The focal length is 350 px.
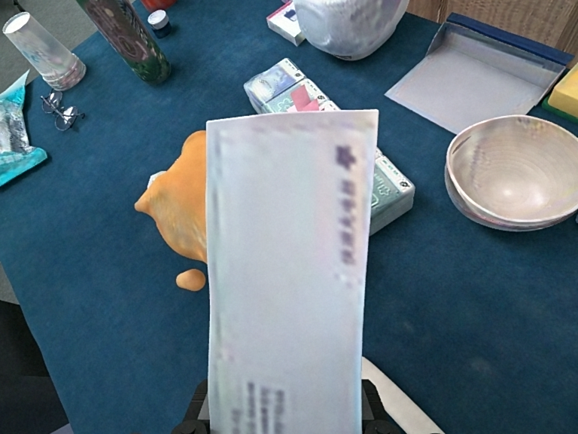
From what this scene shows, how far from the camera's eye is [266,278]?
119 mm

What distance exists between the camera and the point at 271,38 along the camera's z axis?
593 mm

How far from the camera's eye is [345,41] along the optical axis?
0.467 metres

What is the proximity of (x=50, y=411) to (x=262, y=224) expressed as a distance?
689 millimetres

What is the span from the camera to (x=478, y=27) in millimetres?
439

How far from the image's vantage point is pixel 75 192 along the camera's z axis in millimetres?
544

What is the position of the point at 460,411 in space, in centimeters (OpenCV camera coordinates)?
(14.8, 16.8, 30.1)

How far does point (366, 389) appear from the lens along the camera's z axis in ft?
0.503

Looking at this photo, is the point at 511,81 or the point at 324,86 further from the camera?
the point at 324,86

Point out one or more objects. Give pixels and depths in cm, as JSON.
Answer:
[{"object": "grey dustpan", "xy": [452, 93], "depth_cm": 44.8}, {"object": "bottle", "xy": [136, 53], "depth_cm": 55.4}, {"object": "beige bowl", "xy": [509, 151], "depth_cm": 36.5}, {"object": "eyeglasses", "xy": [67, 120], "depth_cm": 62.9}]

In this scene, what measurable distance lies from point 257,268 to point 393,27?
1.644ft

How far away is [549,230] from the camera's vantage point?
13.72 inches

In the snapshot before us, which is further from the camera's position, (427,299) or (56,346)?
(56,346)

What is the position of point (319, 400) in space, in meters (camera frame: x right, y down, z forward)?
(0.011, 0.065, 0.124)

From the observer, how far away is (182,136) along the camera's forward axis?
0.540 m

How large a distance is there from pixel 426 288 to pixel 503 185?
5.22 inches

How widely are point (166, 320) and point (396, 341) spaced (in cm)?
25.7

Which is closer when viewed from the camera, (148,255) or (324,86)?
(148,255)
